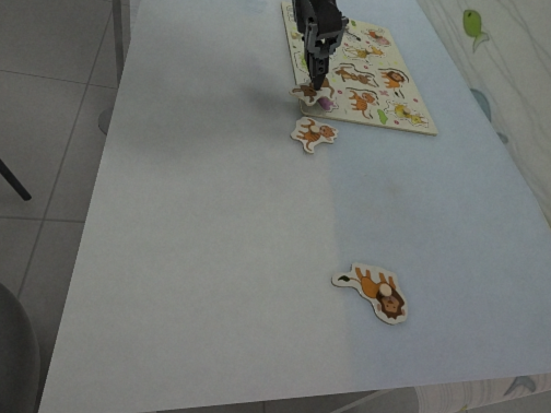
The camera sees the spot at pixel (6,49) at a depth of 144.9 cm.
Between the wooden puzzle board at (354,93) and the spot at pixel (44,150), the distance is 108.4 cm.
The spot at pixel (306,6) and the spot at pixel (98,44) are 149.8 cm apart.
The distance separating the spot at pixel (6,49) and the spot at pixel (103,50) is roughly 32.3 cm.
